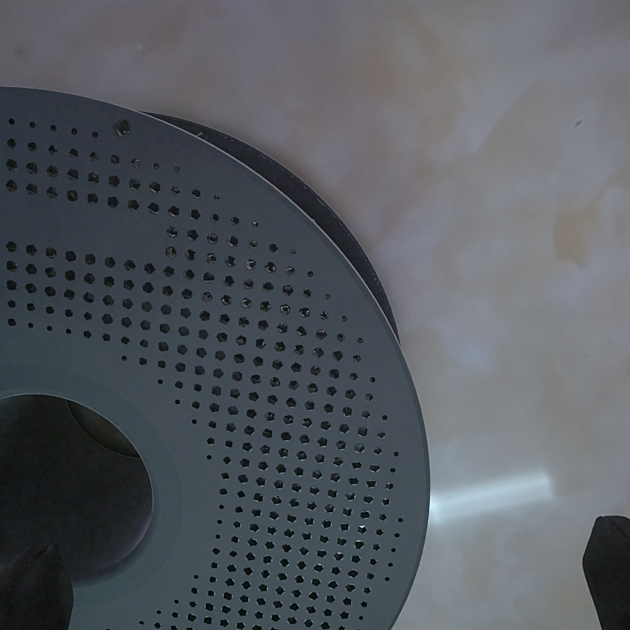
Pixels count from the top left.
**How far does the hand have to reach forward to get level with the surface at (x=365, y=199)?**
11.9 cm

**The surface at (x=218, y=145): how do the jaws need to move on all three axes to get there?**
3.0 cm left, 4.2 cm up, 12.4 cm forward

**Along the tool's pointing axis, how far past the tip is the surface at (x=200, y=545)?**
3.6 cm

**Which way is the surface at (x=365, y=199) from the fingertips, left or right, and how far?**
1.8 cm right

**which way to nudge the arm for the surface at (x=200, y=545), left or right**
left

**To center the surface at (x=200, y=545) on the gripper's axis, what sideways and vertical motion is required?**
3.1 cm left, 4.2 cm down

